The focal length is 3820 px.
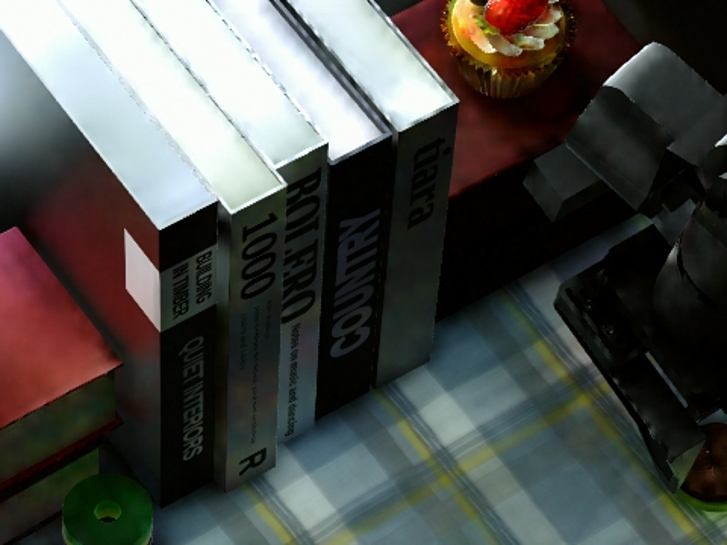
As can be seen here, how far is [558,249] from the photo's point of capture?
200.4 cm

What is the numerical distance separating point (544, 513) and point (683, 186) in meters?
0.23

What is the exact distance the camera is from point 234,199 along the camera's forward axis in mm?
1733

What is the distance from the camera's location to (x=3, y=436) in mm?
1832

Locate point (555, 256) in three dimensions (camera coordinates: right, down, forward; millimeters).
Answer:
(101, -8, 2008)

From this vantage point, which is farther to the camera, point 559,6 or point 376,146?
point 559,6

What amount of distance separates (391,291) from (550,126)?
0.413 feet

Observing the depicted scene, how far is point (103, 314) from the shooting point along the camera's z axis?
184.7cm

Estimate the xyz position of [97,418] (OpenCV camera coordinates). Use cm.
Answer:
(-13.0, 7.2, 187.4)

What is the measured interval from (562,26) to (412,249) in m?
0.15

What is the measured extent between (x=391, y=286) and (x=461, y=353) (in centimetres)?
10.0

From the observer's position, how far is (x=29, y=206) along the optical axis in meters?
1.87

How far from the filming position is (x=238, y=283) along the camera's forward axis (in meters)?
1.77

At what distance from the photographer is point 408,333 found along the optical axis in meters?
1.94

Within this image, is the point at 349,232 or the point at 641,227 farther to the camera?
the point at 641,227

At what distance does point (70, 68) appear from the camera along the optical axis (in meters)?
1.77
